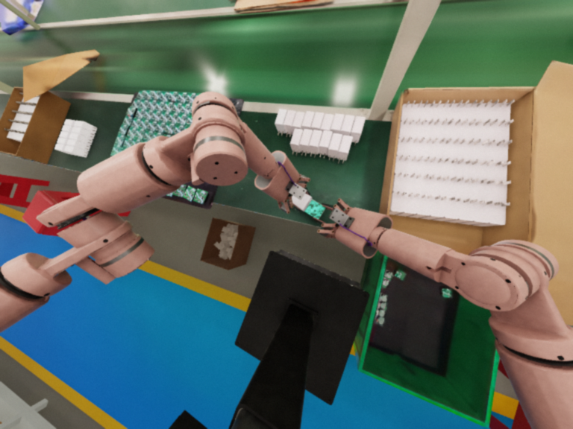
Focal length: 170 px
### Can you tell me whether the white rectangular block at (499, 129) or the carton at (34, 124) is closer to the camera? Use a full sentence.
When the white rectangular block at (499, 129) and the carton at (34, 124) are compared by distance to the camera, the closer is the white rectangular block.

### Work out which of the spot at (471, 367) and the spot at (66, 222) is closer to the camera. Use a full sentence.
In the comparison between the spot at (471, 367) and the spot at (66, 222), the closer to the camera is the spot at (66, 222).

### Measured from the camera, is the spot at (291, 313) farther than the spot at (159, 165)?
Yes.

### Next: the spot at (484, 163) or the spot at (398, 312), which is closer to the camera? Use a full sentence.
Between the spot at (398, 312) and the spot at (484, 163), the nearer to the camera turns out to be the spot at (484, 163).

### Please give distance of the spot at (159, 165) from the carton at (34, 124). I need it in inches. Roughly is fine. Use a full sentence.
Between the spot at (159, 165) and the carton at (34, 124), the distance is 48 inches.

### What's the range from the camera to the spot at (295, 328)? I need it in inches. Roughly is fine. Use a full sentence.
The photo places the spot at (295, 328) at a depth of 27 inches.

